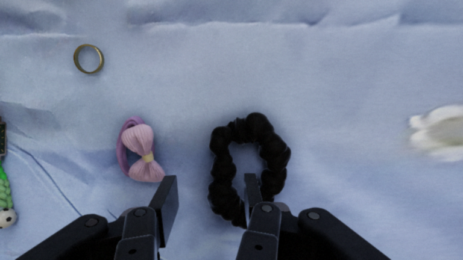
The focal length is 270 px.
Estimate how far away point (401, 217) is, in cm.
23.5
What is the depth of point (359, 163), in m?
0.221
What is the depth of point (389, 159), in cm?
22.1
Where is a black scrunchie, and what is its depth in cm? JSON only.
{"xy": [225, 208], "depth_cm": 20.7}
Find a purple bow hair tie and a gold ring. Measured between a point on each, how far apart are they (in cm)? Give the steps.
Purple bow hair tie: pixel (144, 171), depth ~ 21.2 cm
Gold ring: pixel (76, 61), depth ~ 21.3 cm
Offset across the image ~ 10.3 cm
Depth offset = 21.3 - 21.2 = 0.1 cm
Straight-line distance = sqrt(offset across the image**2 + depth offset**2) = sqrt(10.3**2 + 0.1**2) = 10.3 cm
